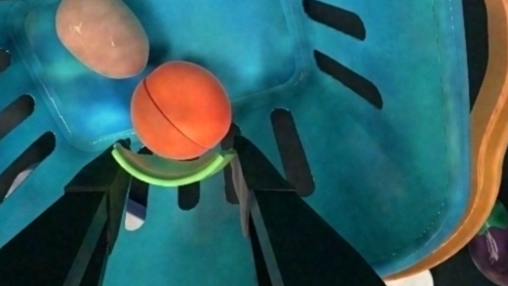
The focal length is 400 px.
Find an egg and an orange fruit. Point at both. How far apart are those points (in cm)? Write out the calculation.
Egg: pixel (103, 35), depth ≈ 21.2 cm
Orange fruit: pixel (172, 138), depth ≈ 21.7 cm
Difference in the image plane ≈ 6.6 cm
Depth difference = 21.7 - 21.2 = 0.5 cm
Total distance = √(difference in the image plane² + depth difference²) = √(6.6² + 0.5²) = 6.6 cm
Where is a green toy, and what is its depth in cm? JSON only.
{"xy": [171, 177], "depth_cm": 9.1}
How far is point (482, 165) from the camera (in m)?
0.146
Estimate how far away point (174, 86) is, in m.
0.215
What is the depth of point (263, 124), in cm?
25.3
